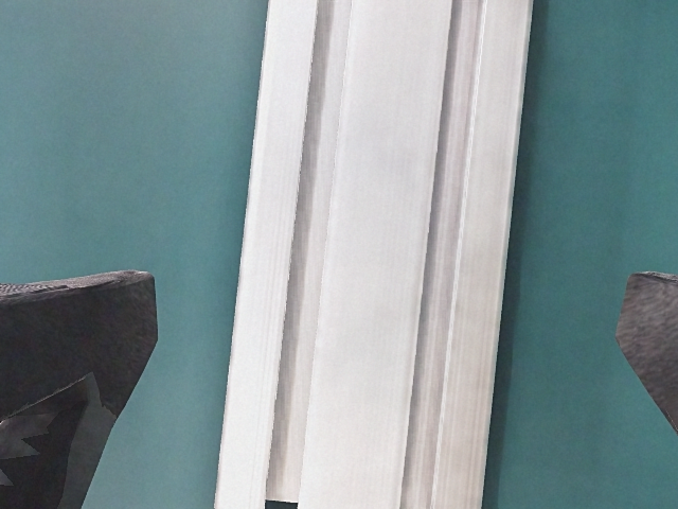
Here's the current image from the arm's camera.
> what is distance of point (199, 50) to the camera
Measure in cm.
19.6 centimeters
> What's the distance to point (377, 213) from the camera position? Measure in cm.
16.7 centimeters
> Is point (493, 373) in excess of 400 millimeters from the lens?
no
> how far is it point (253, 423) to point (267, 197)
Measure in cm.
5.1 centimeters
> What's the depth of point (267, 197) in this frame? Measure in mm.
166 millimeters
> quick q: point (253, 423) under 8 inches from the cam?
yes
